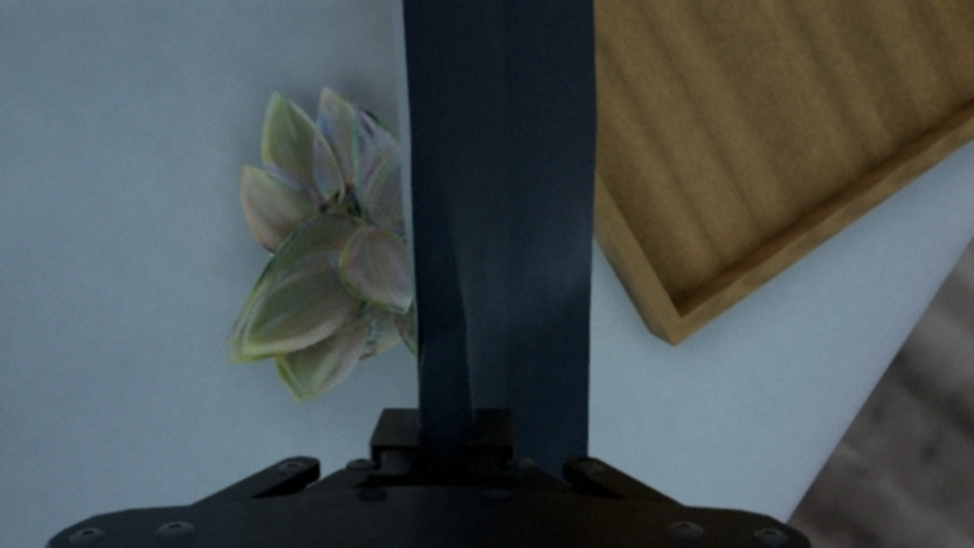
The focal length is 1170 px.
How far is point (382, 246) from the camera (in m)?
0.379
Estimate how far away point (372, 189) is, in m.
0.377
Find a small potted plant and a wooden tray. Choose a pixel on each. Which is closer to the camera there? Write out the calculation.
Small potted plant: at (351, 260), depth ≈ 37.6 cm
Wooden tray: at (946, 142), depth ≈ 47.2 cm
Comparison: 37.6 < 47.2
Closer to the camera: small potted plant
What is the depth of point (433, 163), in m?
0.199
